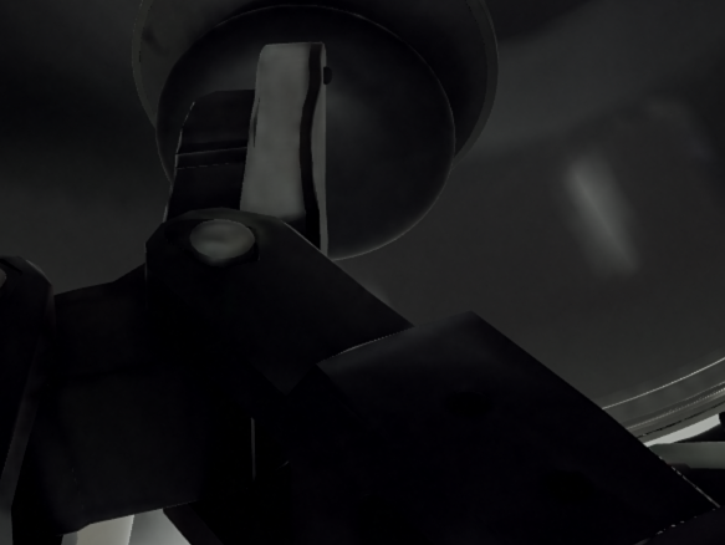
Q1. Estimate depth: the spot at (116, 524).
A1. 48.7 centimeters

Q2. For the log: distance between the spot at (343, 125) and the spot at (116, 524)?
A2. 29.2 centimeters

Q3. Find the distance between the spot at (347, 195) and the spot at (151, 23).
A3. 4.3 centimeters

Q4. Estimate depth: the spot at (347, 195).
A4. 23.1 centimeters

